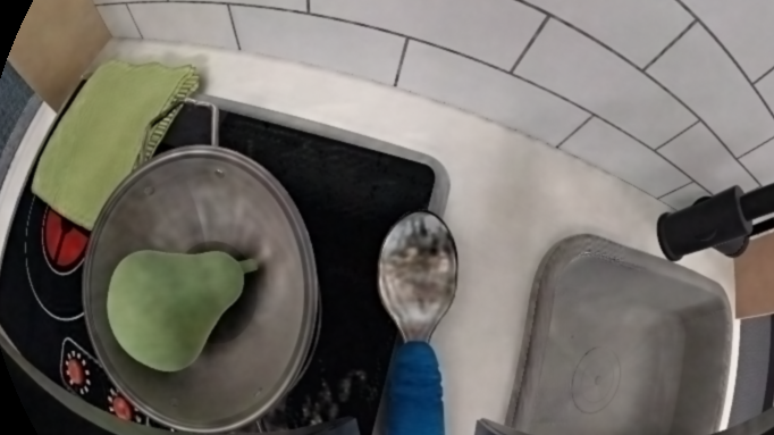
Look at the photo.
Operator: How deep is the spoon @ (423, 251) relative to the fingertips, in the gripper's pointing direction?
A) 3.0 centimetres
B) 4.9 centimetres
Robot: B) 4.9 centimetres
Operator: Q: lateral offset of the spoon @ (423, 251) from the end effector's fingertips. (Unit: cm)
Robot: 0.2 centimetres right
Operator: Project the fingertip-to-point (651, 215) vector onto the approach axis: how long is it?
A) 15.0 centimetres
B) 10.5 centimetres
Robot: B) 10.5 centimetres
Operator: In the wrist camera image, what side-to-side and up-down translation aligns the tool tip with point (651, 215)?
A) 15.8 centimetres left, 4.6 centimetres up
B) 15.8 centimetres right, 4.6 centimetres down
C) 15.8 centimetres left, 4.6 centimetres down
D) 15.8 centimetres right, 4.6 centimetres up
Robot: D) 15.8 centimetres right, 4.6 centimetres up
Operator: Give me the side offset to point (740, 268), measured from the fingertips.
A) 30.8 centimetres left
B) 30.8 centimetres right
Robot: B) 30.8 centimetres right
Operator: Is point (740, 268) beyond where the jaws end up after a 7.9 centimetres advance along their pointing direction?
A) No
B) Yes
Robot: B) Yes
